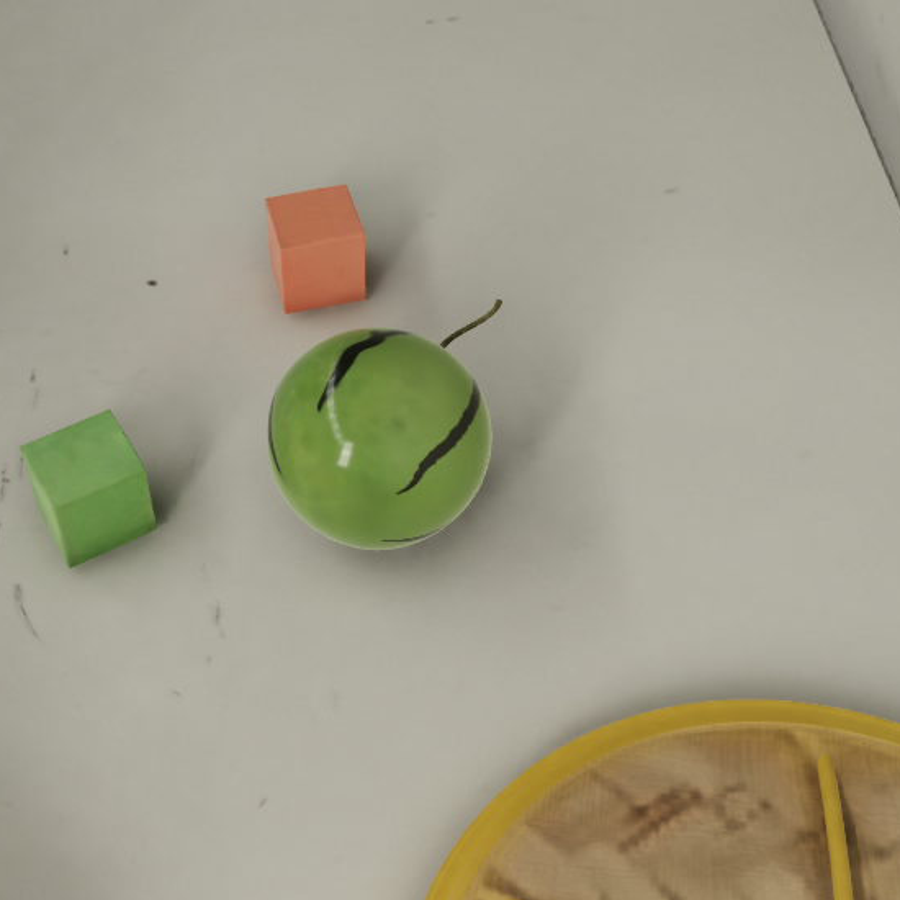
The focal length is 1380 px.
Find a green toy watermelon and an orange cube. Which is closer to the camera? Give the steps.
Green toy watermelon: pixel (398, 457), depth ≈ 43.7 cm
Orange cube: pixel (329, 262), depth ≈ 55.8 cm
Compare the depths: 43.7 < 55.8
Closer: green toy watermelon
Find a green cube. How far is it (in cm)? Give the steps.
Location: (102, 517)
Edge pixels: (64, 427), (117, 546)
Size in the image = √((117 − 64)² + (546 − 427)²) = 130 px
Physical size ≈ 4.7 cm
Distance from the camera = focal length × physical size / size in the image = 1380 × 4.7 / 130 = 49.9 cm
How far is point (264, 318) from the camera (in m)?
0.57
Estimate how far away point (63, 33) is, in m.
0.73
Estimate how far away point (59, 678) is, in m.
0.46
